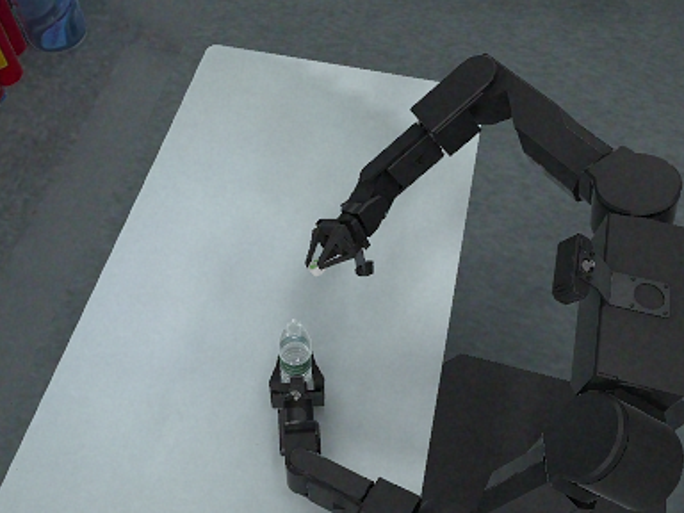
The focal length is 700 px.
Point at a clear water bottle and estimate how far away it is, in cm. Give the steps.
Position in the image: (300, 353)
Edge pixels: (277, 350), (311, 350)
Span in pixels = 311 - 277 = 34 px
Physical span ~ 6.1 cm
Distance = focal length * physical span / span in pixels = 700 * 6.1 / 34 = 125.6 cm
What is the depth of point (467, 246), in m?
2.387
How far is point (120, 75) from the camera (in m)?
2.861
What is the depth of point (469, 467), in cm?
176.7
